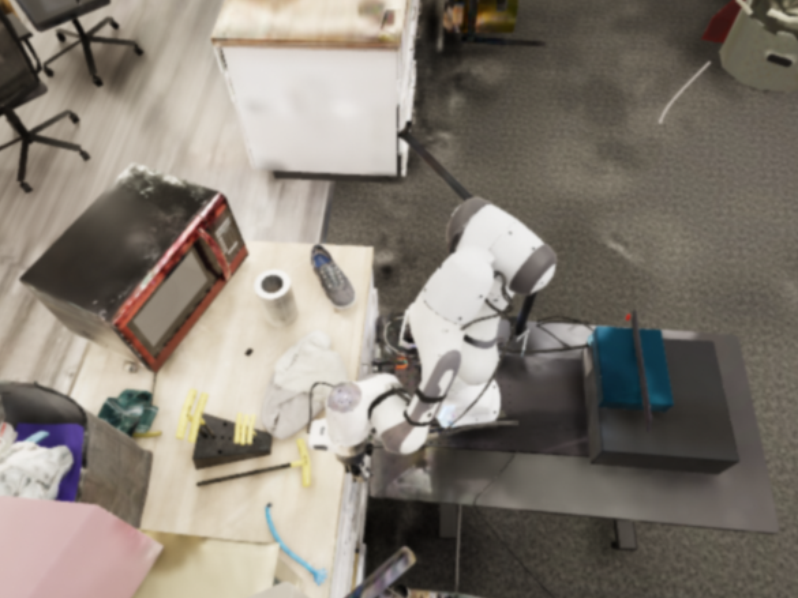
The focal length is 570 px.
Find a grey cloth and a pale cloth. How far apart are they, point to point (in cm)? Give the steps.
Grey cloth: pixel (288, 407), depth ≈ 154.0 cm
Pale cloth: pixel (311, 357), depth ≈ 159.5 cm
Gap across the image ≈ 14.8 cm
Depth gap = 159.5 − 154.0 = 5.5 cm
Straight-line distance = √(gap across the image² + depth gap²) = √(14.8² + 5.5²) = 15.8 cm
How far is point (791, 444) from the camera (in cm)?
231.4
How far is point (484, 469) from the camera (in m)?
1.579
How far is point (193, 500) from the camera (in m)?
1.461
